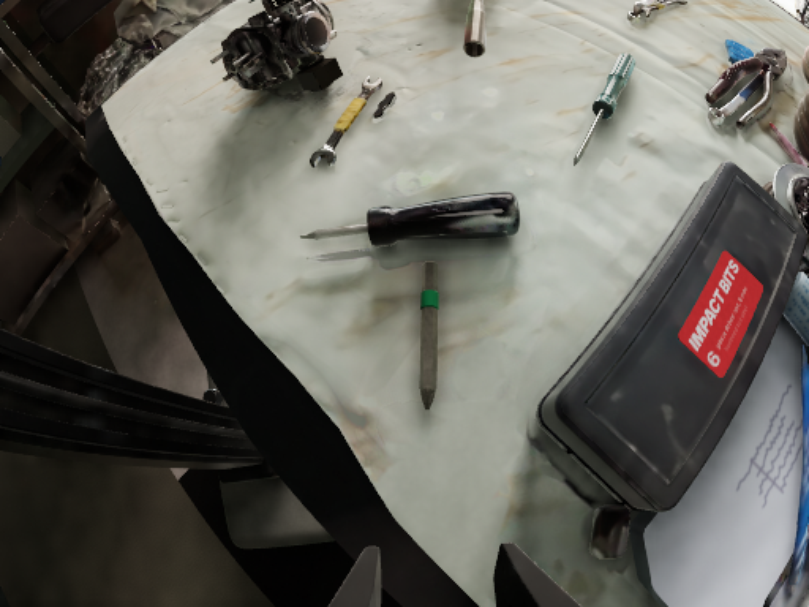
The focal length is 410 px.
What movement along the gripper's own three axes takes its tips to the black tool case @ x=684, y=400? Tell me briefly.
Looks like 4.6in right, 0.0in up and 2.7in forward.
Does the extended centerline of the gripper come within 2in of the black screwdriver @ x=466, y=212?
nope
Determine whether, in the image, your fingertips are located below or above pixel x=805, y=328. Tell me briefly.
In the image, the fingertips are below pixel x=805, y=328.
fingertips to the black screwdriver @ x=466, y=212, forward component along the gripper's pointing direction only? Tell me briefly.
Around 6.5in to go.
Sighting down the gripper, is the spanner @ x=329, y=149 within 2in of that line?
nope
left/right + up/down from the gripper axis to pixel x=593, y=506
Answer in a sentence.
It's 3.6in right and 2.7in down.
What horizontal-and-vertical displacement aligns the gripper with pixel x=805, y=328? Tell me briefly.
Just 8.9in right and 1.1in up.
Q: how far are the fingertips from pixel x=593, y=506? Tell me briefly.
Around 5.5in, I'd say.
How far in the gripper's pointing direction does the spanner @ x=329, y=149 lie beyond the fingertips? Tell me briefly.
9.2in or so.
